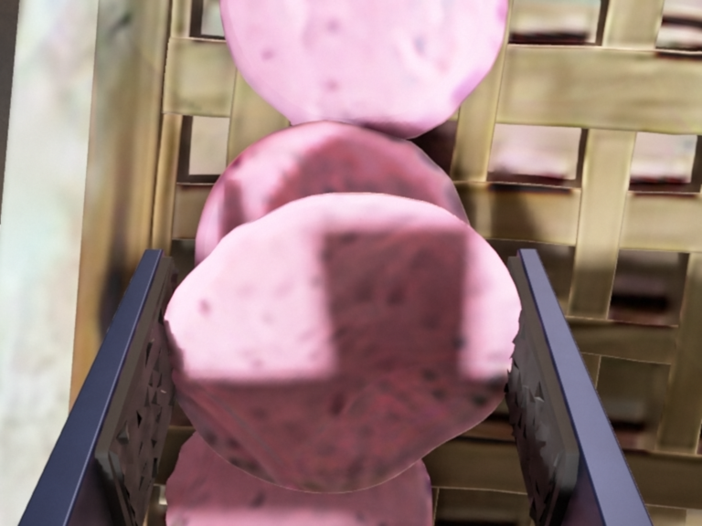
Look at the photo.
Operator: Which lies at the greater depth: pixel (x=324, y=421) or pixel (x=134, y=164)?
A: pixel (x=134, y=164) B: pixel (x=324, y=421)
Robot: A: pixel (x=134, y=164)
Operator: Which lies at the greater depth: the pink disc @ (x=366, y=342) or pixel (x=407, y=477)?
A: the pink disc @ (x=366, y=342) B: pixel (x=407, y=477)
Robot: B: pixel (x=407, y=477)
Operator: Which lies at the greater depth: pixel (x=452, y=415) or pixel (x=623, y=107)?
A: pixel (x=623, y=107) B: pixel (x=452, y=415)
Robot: A: pixel (x=623, y=107)
